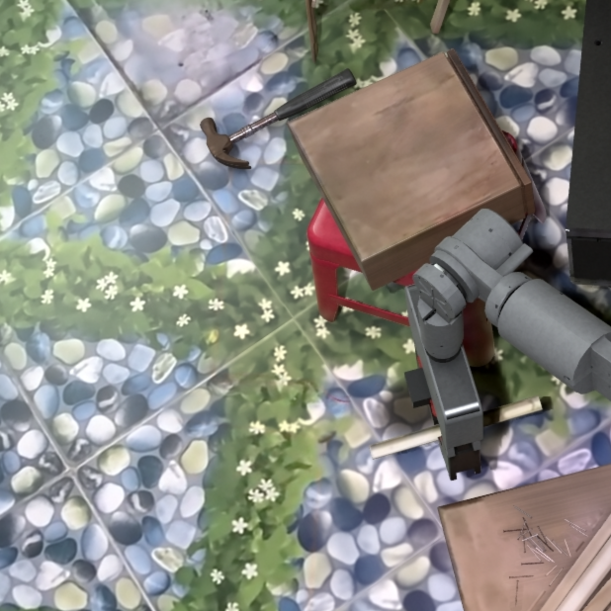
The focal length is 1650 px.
Between the surface at 139,94 and the thin tan stick at 419,437, what's the distance?
A. 0.6 m
B. 0.4 m
C. 0.9 m
D. 0.3 m
C
Where along the depth axis is the red plastic stool at 324,254, counting from the camera?
A. 0.4 m
B. 2.2 m
C. 0.7 m
D. 1.3 m
B
The surface at 142,101 and the thin tan stick at 419,437: which is further from the camera?
A. the thin tan stick at 419,437
B. the surface at 142,101
B
i need the depth for the broad pale stick at 595,572
A. 2.0 m
B. 4.7 m
C. 1.3 m
D. 3.1 m
A
How much larger is the depth of the surface at 139,94 than that of the surface at 547,295?
A. 0.4 m
B. 1.0 m
C. 0.7 m
B
Is the separation between the brown wooden box at 412,130 and the camera under 1 m?
A. Yes
B. No
B
Give me the depth of the surface at 318,27.
A. 2.7 m
B. 5.3 m
A
